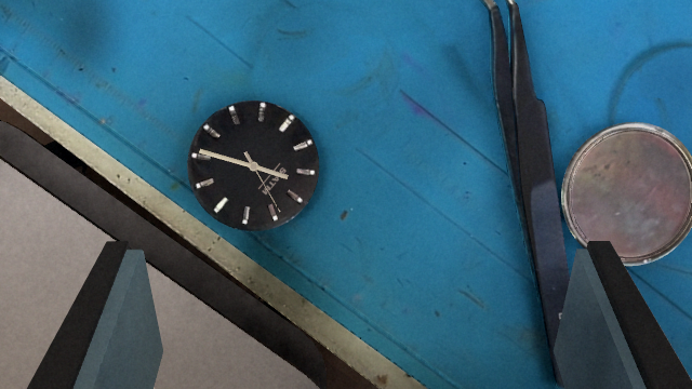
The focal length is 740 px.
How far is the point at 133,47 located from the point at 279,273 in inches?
2.75

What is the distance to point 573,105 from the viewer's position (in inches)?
7.89

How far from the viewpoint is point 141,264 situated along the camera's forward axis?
14.1cm

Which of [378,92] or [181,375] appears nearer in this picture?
[378,92]

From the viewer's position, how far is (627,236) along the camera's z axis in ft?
0.66

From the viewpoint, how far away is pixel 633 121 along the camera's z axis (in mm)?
202

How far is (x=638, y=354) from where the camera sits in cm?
11.8

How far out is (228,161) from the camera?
0.621 ft

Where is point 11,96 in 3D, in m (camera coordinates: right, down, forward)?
(-0.087, -0.025, 0.191)

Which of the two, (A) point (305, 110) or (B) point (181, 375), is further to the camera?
(B) point (181, 375)

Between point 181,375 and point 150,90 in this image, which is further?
point 181,375

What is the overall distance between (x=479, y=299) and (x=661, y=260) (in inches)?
2.06

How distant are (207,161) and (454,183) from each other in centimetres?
6.6

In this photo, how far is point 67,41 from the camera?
188mm

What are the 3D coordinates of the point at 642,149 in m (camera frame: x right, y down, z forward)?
(0.080, -0.012, 0.200)

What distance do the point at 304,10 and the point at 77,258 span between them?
1.795ft

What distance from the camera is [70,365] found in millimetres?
116
